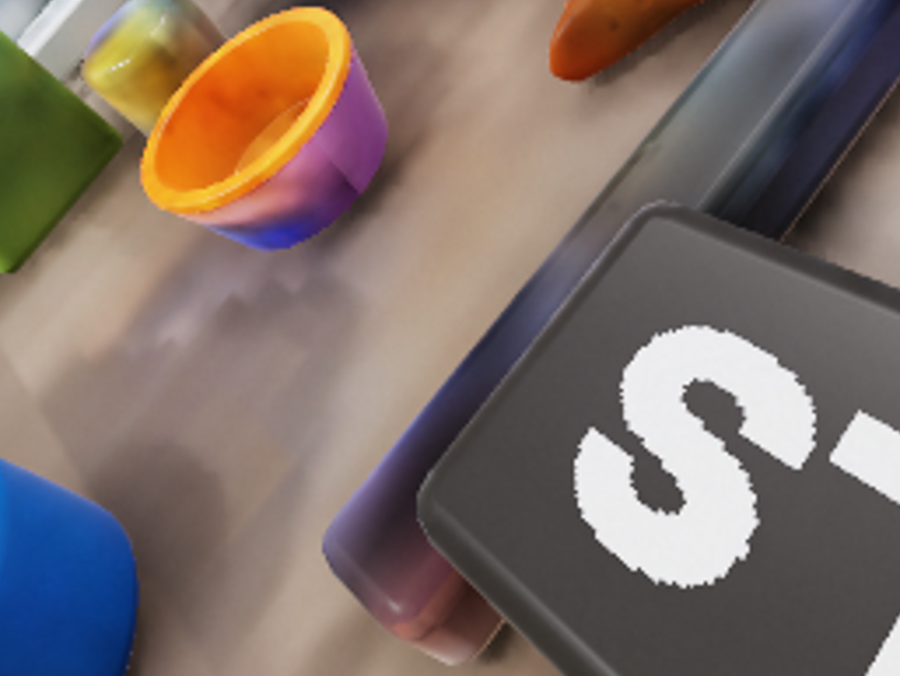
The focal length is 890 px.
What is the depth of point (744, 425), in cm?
7.3
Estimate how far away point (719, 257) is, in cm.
8.4
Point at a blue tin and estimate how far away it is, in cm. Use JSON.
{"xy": [5, 649], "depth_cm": 12.8}
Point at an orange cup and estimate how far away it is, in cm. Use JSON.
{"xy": [271, 64], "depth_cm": 20.9}
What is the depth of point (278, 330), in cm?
17.7
